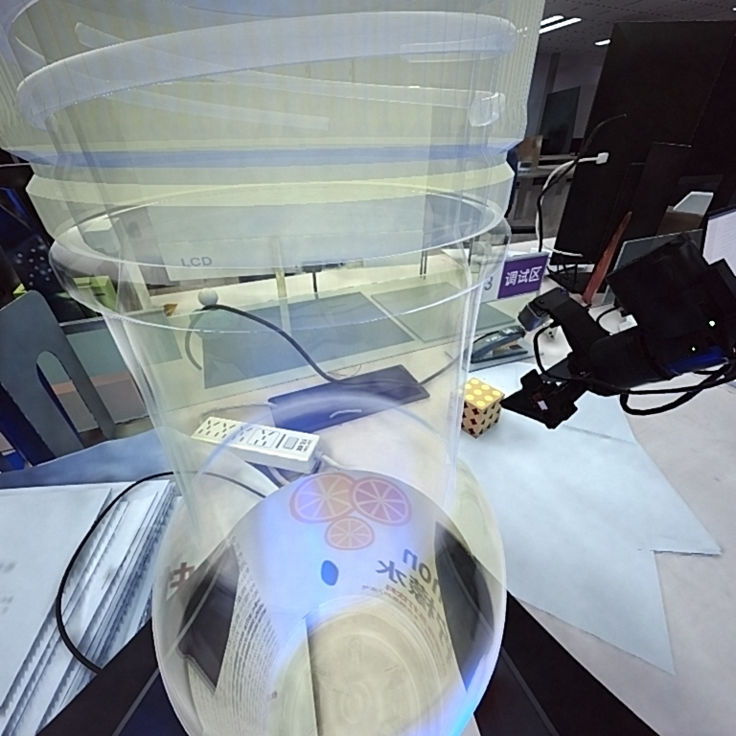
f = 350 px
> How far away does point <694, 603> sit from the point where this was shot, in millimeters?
332
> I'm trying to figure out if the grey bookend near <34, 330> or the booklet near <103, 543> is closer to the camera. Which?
booklet
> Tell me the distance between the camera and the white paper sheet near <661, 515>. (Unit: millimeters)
408
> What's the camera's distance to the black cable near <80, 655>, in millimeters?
241
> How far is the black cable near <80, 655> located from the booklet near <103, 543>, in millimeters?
90
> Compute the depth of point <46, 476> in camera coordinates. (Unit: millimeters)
373
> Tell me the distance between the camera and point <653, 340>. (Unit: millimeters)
303
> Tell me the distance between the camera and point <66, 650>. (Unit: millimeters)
246
